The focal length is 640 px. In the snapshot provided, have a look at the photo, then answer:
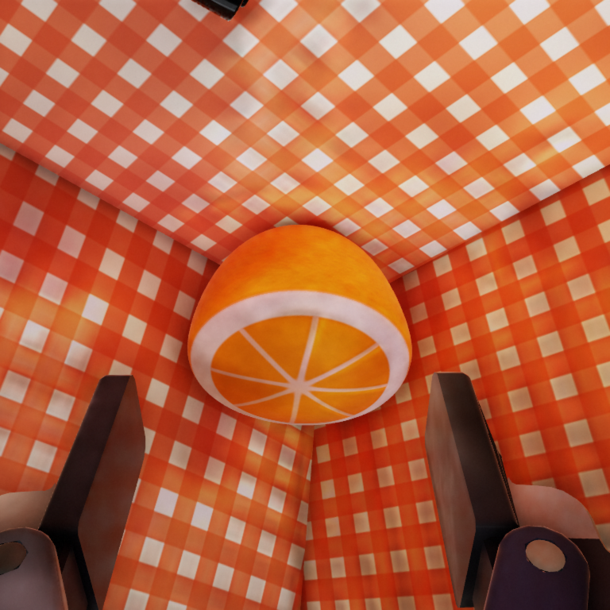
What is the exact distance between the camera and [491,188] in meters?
0.154

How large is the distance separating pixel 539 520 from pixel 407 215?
0.086 metres

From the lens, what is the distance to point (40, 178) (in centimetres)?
15.5

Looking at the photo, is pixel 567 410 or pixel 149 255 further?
pixel 149 255

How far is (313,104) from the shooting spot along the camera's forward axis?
13.7 centimetres

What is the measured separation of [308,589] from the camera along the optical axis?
0.580 ft

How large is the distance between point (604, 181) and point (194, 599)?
0.455ft

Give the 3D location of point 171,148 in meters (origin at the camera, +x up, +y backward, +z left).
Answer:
(0.036, -0.149, 0.031)

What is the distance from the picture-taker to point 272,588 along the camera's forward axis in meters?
0.173

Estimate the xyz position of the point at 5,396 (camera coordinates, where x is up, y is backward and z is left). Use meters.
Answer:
(-0.020, -0.140, 0.065)

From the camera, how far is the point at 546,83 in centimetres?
12.9

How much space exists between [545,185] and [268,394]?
0.082 metres

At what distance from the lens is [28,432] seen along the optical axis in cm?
14.1

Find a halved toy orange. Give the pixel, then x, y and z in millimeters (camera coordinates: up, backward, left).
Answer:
(285, 342), at (-8, -140, 4)

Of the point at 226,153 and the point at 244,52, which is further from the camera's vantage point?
the point at 226,153

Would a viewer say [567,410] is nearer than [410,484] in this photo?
Yes

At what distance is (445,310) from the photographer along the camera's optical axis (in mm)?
168
